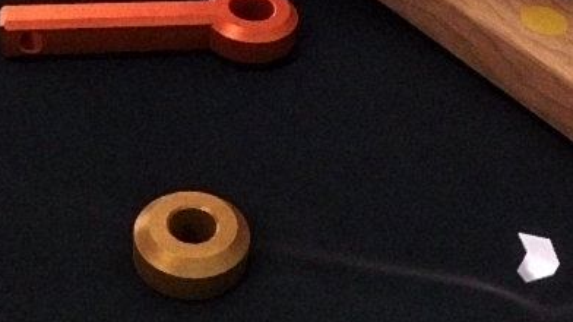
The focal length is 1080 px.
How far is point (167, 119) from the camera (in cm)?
27.9
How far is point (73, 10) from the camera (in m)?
0.29
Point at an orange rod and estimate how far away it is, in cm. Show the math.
Position in the image: (205, 25)
Opposite edges: (0, 24), (296, 24)
Span in the image = 296 - 0 = 296 px
Physical span ≈ 7.9 cm
Distance from the camera = focal length · physical span / span in the image = 1080 · 7.9 / 296 = 28.8 cm
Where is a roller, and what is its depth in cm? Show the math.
Position in the image: (224, 256)
Opposite edges: (133, 245), (248, 245)
Span in the image = 248 - 133 = 115 px
Physical span ≈ 2.5 cm
Distance from the camera = focal length · physical span / span in the image = 1080 · 2.5 / 115 = 23.5 cm
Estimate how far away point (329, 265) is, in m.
0.24
